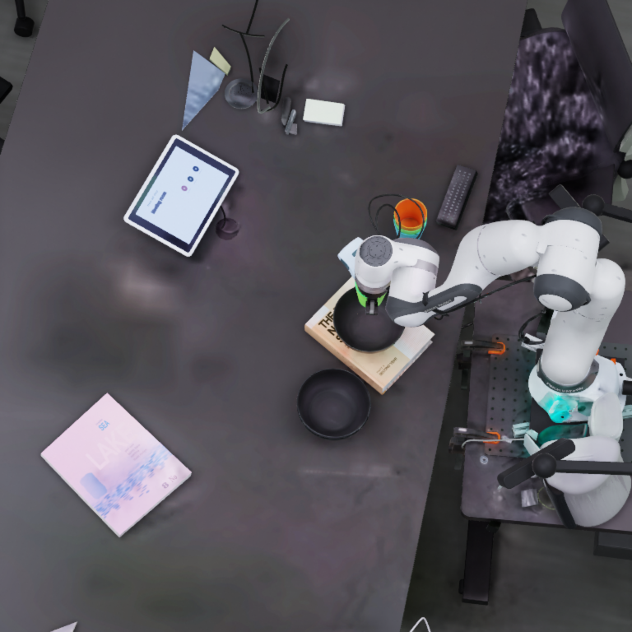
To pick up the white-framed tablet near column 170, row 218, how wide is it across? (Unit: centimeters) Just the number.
19
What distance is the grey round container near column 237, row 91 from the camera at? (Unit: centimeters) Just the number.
495
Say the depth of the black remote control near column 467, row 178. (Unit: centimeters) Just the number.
484
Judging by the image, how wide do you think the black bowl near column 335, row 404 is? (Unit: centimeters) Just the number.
17
